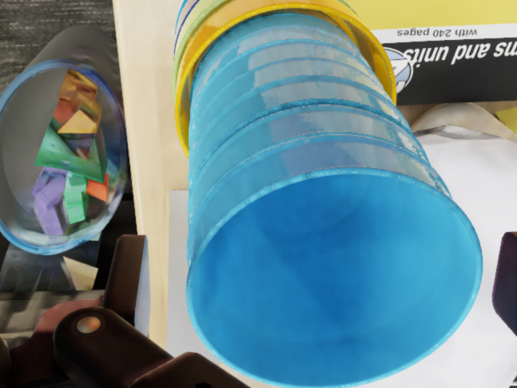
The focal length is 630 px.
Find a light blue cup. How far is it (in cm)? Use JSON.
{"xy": [357, 254], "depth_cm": 20.8}
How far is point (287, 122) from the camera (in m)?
0.16
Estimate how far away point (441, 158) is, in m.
0.40
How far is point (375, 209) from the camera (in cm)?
21.3
